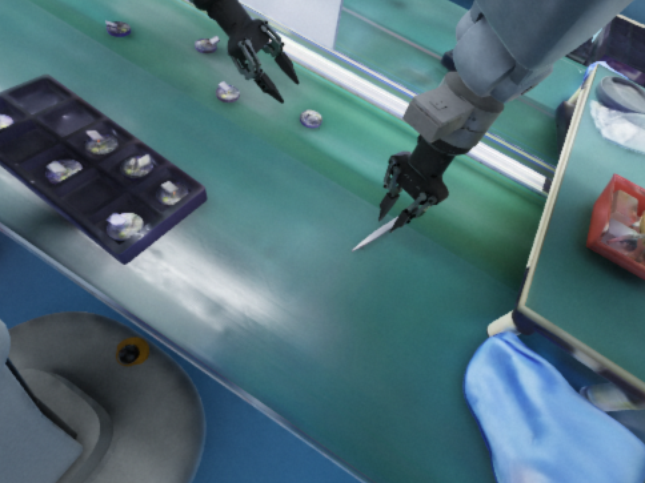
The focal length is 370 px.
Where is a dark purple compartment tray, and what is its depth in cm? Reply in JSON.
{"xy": [39, 117], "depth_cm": 55.6}
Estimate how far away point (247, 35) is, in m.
0.604
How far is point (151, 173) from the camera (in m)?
0.537
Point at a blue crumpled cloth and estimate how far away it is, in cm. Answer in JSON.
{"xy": [516, 386], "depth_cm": 44.2}
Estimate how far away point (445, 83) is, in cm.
40.4
